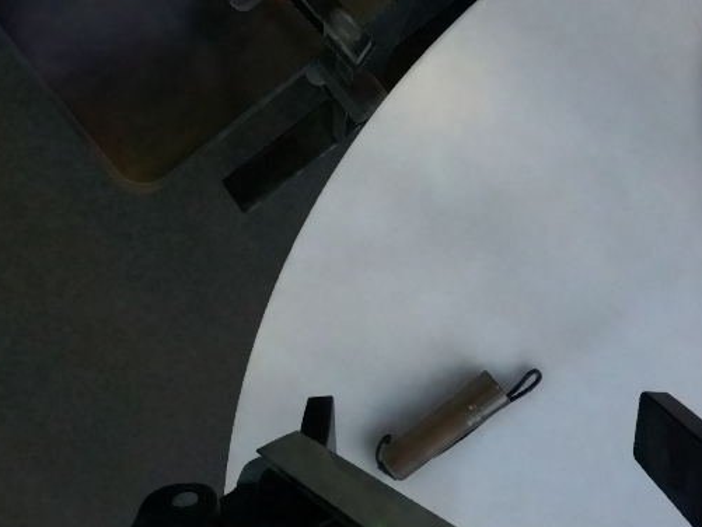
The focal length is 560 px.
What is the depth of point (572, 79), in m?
0.359
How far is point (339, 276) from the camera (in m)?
0.368
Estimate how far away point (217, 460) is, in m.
1.138
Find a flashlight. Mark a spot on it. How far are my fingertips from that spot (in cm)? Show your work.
Where the fingertips would meet: pixel (479, 406), depth: about 17.1 cm
Flashlight: pixel (423, 436), depth: about 36.3 cm
Ahead = object depth - fingertip depth = 36.3 - 17.1 = 19.2 cm
Right of the fingertips: about -0.4 cm
Down from the fingertips: about 5.1 cm
Total distance = sqrt(ahead^2 + right^2 + down^2) = sqrt(19.2^2 + (-0.4)^2 + 5.1^2) = 19.9 cm
